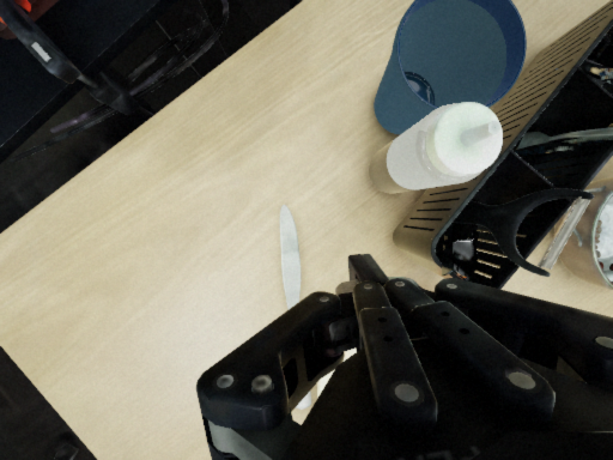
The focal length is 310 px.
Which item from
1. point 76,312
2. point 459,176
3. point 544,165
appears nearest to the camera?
point 459,176

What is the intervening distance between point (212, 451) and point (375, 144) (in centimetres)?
30.0

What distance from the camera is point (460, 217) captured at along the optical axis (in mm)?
270

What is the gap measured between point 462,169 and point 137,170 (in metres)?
0.304

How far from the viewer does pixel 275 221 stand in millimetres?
329

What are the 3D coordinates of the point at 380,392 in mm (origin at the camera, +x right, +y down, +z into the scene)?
(16, 35, 68)

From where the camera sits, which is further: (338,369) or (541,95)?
(541,95)

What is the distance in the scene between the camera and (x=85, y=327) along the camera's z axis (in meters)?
0.334

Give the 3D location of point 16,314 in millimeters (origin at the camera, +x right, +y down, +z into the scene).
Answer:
(-310, 90, 331)

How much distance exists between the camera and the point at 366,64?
318 mm

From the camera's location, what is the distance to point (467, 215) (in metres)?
0.263

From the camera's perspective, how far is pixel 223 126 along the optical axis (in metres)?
0.321

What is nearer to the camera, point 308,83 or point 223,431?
point 223,431

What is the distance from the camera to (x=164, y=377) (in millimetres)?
339

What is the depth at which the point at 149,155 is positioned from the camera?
0.322 meters

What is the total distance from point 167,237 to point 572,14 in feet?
1.571

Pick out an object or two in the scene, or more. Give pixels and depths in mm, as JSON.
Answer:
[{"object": "silver utensil", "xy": [295, 272], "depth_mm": 330}, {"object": "black utensil", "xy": [514, 211], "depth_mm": 230}, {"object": "squeeze bottle", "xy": [404, 151], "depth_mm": 210}]

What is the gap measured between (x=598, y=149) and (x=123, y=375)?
1.581 feet
